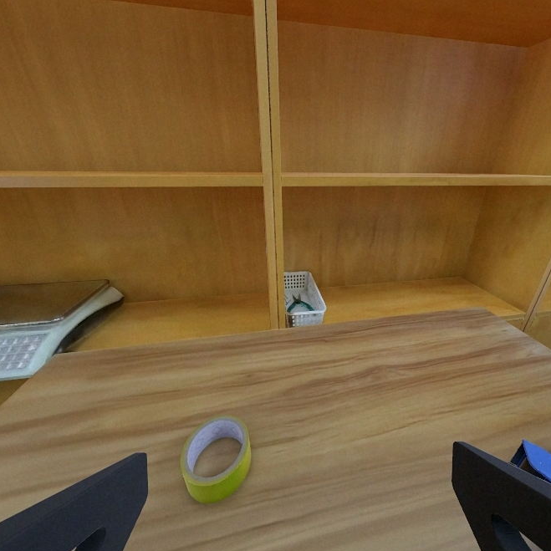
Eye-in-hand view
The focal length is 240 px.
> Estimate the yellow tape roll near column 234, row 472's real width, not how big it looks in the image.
97 mm
